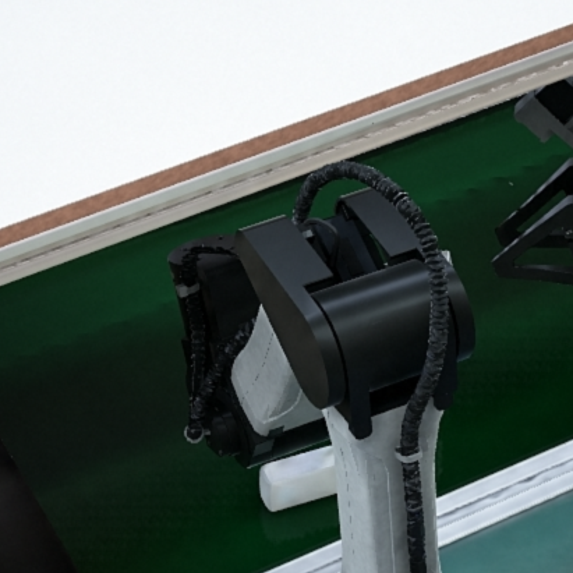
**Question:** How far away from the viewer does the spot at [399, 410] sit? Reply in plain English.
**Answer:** 1.22 meters from the camera.

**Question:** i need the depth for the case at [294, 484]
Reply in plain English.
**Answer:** The depth is 1.60 meters.

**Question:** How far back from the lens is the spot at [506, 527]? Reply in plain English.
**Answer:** Estimated at 1.60 meters.

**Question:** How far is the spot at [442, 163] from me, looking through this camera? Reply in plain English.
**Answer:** Around 1.89 meters.

